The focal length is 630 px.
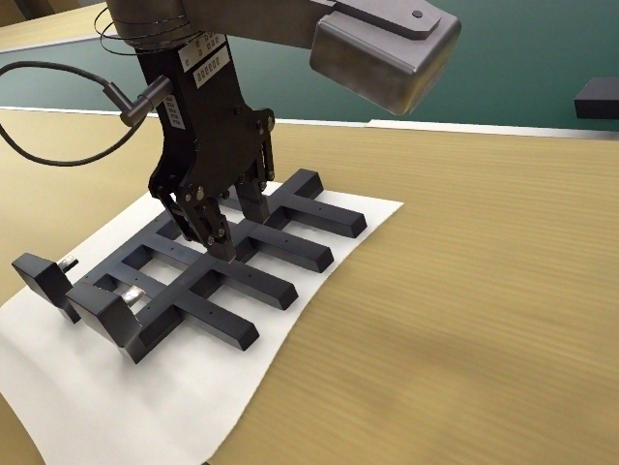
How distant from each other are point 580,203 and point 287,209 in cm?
22.0

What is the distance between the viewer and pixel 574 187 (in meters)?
0.433

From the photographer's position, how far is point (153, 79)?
1.075ft

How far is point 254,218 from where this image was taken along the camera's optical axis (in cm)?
42.9

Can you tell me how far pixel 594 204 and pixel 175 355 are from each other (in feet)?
0.979

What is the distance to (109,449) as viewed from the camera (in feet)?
1.336

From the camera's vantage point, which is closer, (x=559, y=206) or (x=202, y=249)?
(x=559, y=206)

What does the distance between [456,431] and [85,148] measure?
789 millimetres

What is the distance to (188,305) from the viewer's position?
460mm

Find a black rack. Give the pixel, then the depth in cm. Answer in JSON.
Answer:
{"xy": [202, 276], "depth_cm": 48.2}

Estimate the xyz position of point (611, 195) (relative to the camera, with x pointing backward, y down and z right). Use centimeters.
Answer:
(-41.2, -2.4, 19.4)

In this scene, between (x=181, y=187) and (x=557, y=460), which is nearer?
(x=557, y=460)

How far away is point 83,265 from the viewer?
2.030 ft

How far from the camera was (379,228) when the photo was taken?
481 millimetres

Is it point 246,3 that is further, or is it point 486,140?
point 486,140

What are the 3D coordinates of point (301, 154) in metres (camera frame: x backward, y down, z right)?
(-0.636, -0.078, -0.008)

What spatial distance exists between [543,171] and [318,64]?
0.262 m

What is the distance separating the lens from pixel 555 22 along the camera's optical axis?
674 mm
